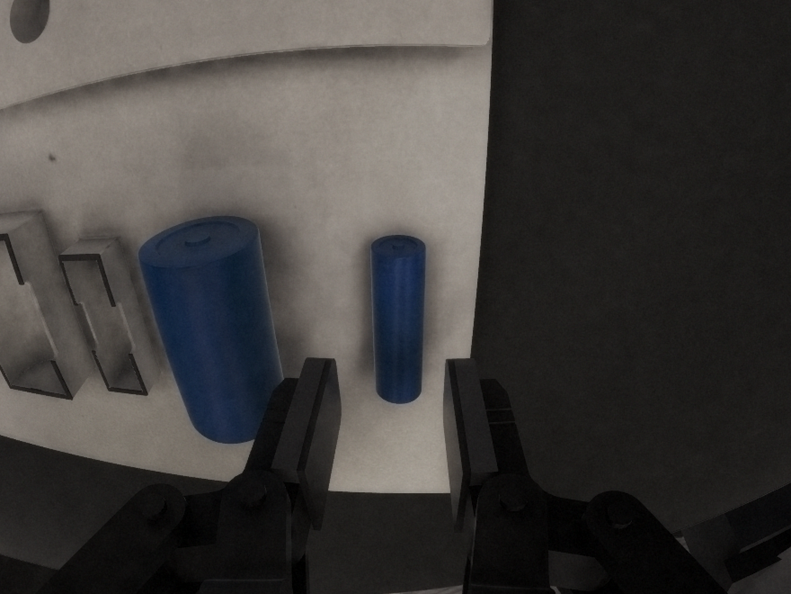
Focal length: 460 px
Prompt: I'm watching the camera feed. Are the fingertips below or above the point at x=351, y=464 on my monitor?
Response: above

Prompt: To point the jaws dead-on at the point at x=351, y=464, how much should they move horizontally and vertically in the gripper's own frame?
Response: 1.8 centimeters left, 6.8 centimeters down

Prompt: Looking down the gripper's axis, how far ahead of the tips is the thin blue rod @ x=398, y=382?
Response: 2.0 centimeters

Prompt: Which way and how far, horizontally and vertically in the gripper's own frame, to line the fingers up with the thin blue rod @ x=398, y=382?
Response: 0.2 centimeters right, 1.0 centimeters down

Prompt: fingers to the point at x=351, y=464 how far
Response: 7.8 centimeters

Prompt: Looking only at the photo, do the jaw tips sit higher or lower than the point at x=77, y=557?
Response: higher

